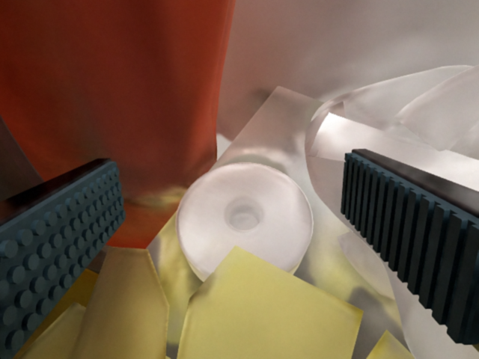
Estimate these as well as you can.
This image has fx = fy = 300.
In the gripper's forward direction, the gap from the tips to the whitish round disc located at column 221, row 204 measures 1.5 cm.
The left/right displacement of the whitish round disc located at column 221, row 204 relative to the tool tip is 0.5 cm left.
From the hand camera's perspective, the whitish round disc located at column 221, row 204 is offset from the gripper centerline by 1.7 cm down.
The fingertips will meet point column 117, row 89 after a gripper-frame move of 4.4 cm left, 3.3 cm up and 1.0 cm forward.
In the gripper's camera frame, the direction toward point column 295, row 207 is down.
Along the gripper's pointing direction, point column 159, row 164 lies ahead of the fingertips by 5.7 cm.
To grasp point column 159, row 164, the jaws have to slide left.
